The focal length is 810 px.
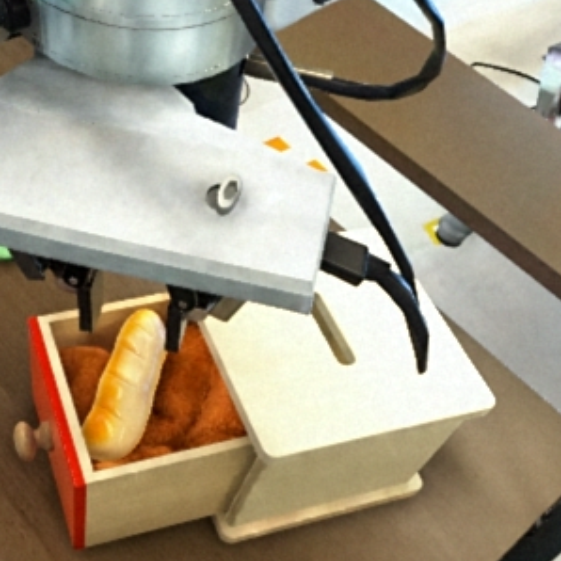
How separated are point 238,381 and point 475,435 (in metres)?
0.25

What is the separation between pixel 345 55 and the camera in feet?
2.21

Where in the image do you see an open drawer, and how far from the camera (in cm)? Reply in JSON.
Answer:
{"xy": [130, 497], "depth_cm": 43.1}

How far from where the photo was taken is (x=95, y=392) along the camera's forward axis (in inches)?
18.18

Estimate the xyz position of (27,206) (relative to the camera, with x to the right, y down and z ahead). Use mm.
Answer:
(-70, -21, 219)

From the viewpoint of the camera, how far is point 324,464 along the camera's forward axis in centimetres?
46.8

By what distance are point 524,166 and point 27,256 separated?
40.5 cm

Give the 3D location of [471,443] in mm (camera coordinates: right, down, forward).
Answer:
(138, 121, 609)

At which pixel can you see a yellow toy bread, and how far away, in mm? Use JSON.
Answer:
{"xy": [140, 339], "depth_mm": 461}

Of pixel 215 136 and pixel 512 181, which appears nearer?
pixel 215 136

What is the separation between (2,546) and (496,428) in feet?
1.22

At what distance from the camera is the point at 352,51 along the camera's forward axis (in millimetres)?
680

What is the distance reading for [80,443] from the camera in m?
0.41

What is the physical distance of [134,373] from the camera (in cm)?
44.8

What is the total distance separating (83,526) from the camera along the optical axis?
0.44 meters

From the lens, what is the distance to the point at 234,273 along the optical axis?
0.22 meters

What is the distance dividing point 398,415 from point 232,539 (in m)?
0.13
